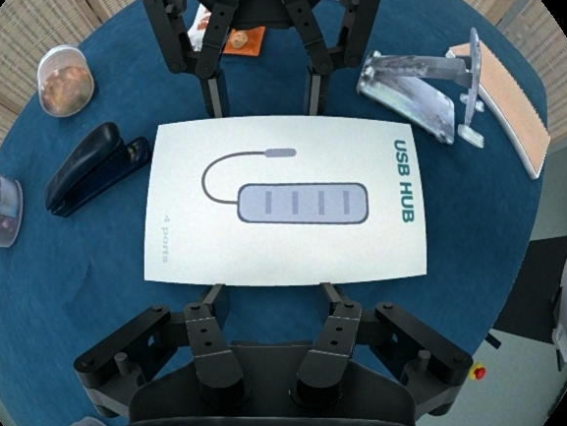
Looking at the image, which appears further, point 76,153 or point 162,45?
point 76,153

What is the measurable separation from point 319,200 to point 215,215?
6.6 cm

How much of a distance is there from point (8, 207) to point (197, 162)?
0.892ft

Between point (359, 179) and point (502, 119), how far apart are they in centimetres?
26.0

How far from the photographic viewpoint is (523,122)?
0.20 m

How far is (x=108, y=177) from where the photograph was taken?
16.9 centimetres

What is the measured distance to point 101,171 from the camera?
16.9cm

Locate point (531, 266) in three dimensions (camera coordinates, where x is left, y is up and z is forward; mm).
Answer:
(-454, -94, 253)

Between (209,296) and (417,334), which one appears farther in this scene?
(209,296)

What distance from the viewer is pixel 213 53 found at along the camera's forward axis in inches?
4.52

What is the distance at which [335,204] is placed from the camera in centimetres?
14.7

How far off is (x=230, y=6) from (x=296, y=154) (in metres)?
0.10

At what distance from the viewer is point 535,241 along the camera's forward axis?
0.28 meters

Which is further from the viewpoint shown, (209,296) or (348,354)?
(209,296)

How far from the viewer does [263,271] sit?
14.0 cm

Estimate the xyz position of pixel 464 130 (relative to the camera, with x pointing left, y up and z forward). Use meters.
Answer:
(-0.161, 0.073, 0.158)

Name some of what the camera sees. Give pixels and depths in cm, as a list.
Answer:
- black stapler [102,171]: 16.9 cm
- white box [364,176]: 15.0 cm
- clear jar [63,68]: 13.2 cm
- beige notebook [514,123]: 19.2 cm

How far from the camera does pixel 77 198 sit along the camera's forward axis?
0.17 meters
